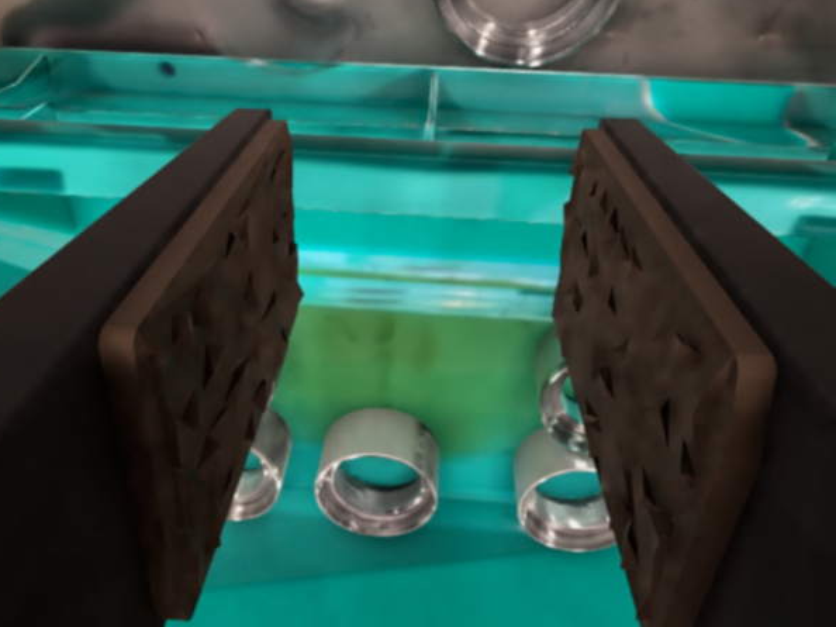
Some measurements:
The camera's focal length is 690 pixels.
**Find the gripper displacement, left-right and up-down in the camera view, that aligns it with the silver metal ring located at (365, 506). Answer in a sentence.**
For the TCP to aim directly at the silver metal ring located at (365, 506), the required in-plane correction is 1.3 inches to the left and 11.6 inches down.

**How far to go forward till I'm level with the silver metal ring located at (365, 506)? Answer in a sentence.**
The silver metal ring located at (365, 506) lies ahead of the gripper tips, along the gripper axis, by 9.3 inches.

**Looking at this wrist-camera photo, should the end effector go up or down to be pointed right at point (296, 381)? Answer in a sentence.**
To point right at point (296, 381), the image-frame shift for the gripper is down.

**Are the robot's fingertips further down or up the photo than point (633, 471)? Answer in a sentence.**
In the photo, the robot's fingertips appear further up.

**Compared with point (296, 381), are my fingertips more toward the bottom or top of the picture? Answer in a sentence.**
The fingertips are nearer the top of the picture than point (296, 381).

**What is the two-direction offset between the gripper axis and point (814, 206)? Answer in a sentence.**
It's 4.2 inches to the right and 1.5 inches down in the gripper's frame.

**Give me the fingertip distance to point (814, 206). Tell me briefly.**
Point (814, 206) is located 6.2 inches from the end effector's fingertips.

